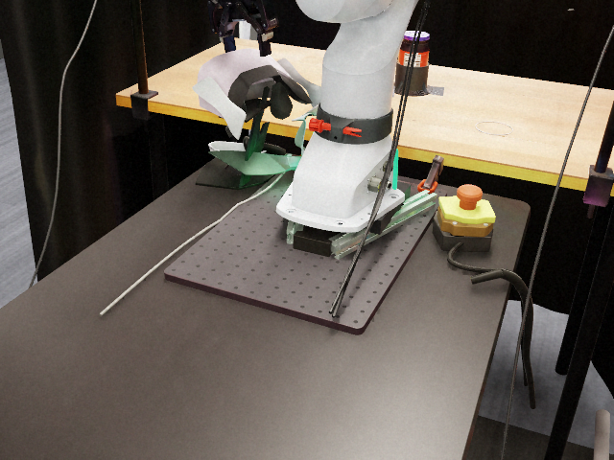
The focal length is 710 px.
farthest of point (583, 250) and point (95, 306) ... Point (583, 250)
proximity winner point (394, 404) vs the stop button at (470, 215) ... Point (394, 404)
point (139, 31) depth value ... 159 cm
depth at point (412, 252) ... 111 cm
